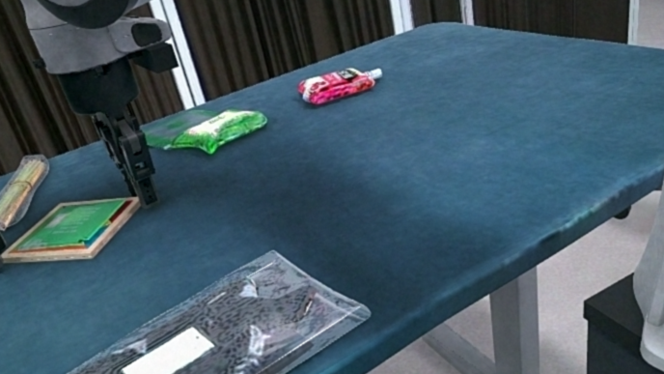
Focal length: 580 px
The green snack bag at pixel 223,125 is at a depth of 84.0cm.
Looking through the camera, the green square packet at pixel 71,218 is about 68.7cm away.
From the lens, the red pouch at pixel 334,82 is about 90.8cm away.
Comparing how far point 201,265 and point 468,119 are from the camera, the nearer is point 201,265.
Point 410,19 sits 142.9cm from the camera.
